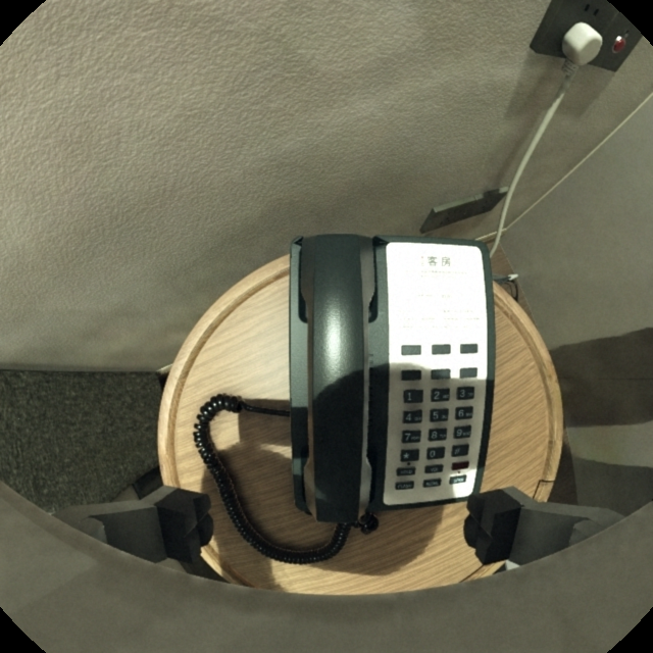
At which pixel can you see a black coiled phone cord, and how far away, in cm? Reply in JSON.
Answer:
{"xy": [269, 550], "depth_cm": 21.0}

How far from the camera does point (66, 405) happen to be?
0.356 meters

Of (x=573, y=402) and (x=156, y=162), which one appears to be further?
(x=573, y=402)

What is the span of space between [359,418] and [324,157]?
20.6 cm

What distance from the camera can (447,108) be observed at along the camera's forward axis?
197 mm

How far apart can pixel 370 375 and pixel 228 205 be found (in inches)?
7.32

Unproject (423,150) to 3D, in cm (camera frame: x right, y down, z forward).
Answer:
(10.0, -18.1, 25.7)

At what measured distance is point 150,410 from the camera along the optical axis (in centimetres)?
60.2

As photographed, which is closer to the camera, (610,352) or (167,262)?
(167,262)

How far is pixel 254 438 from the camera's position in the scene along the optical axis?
0.773 feet

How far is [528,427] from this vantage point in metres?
0.227

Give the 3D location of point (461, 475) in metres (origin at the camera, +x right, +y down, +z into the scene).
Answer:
(0.105, 0.116, 0.194)

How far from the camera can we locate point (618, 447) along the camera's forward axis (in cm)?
48.0

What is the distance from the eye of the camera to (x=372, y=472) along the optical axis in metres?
0.202

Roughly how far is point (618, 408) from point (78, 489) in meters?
1.160

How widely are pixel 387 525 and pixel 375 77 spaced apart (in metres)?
0.356

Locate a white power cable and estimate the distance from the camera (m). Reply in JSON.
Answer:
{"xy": [546, 118], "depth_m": 0.185}

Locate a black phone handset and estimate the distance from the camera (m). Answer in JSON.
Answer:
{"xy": [339, 497], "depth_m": 0.165}

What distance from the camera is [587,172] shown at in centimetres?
38.3

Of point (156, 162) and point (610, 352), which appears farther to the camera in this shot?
point (610, 352)
